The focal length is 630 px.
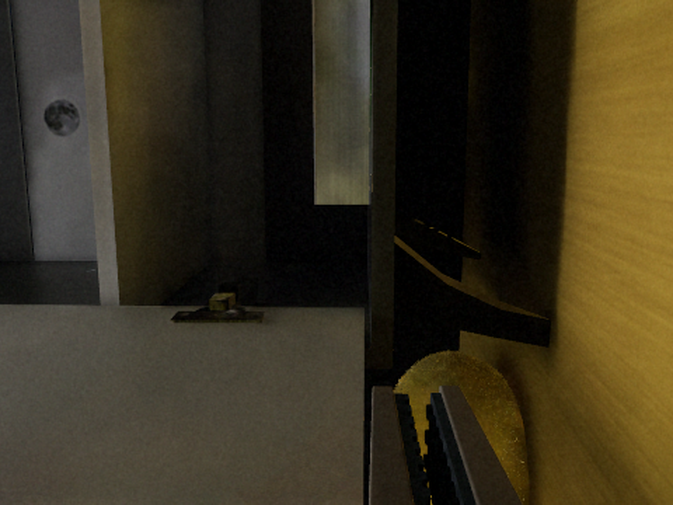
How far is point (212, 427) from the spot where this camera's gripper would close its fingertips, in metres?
0.155

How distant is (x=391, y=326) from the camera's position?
1.385 ft

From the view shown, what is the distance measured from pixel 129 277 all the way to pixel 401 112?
1.732ft

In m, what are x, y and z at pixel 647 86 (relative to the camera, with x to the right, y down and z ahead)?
(0.144, -0.077, 0.293)

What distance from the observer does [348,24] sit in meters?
0.431

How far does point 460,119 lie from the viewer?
88.1 centimetres

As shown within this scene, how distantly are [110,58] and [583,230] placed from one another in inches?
12.88

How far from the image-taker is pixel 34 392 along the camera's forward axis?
30.1 centimetres

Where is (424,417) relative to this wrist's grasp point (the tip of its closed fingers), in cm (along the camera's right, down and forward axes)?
(5.2, 9.1, 36.1)

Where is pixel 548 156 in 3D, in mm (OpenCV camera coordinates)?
(150, -68, 444)

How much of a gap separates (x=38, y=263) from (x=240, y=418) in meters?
0.531

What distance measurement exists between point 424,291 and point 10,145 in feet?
1.705

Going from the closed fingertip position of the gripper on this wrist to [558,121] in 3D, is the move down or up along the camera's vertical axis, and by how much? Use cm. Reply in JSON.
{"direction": "up", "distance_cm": 12.7}

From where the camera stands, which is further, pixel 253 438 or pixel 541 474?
pixel 541 474

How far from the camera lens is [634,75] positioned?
1.006ft

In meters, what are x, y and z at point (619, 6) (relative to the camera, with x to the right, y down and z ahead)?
(0.146, -0.127, 0.325)

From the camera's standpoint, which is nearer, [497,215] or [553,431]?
[553,431]

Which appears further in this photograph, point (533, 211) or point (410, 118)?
point (410, 118)

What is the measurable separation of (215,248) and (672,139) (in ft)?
1.734

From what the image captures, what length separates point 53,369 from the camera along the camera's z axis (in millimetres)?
329

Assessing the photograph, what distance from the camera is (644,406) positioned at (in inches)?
11.60

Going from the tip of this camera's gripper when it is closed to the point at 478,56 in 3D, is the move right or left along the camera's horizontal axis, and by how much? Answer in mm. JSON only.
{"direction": "right", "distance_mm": 143}

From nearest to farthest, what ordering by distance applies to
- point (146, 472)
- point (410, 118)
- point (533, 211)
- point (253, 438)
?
point (146, 472) → point (253, 438) → point (533, 211) → point (410, 118)

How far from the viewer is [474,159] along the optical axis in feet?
2.401

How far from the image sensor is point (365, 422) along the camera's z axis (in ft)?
2.928

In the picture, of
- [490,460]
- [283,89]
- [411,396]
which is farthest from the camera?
[283,89]

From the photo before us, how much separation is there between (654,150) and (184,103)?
1.436ft
